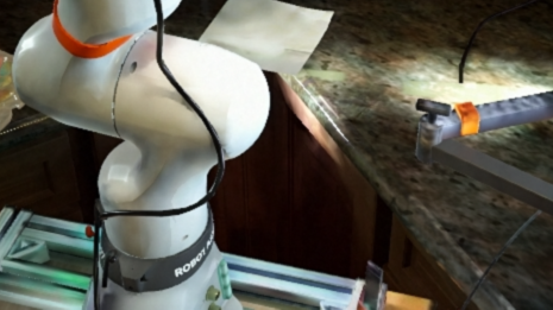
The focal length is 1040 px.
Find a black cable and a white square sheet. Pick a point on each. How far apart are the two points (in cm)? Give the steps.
Black cable: at (469, 46), depth ≈ 148.9 cm
White square sheet: at (280, 33), depth ≈ 149.9 cm
Gap across the image ≈ 27.1 cm
Depth gap = 149.9 − 148.9 = 1.0 cm
Straight-line distance = √(gap across the image² + depth gap²) = √(27.1² + 1.0²) = 27.1 cm
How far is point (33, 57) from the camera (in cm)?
97.9
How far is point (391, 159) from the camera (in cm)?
131.9
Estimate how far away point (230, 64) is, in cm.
97.1
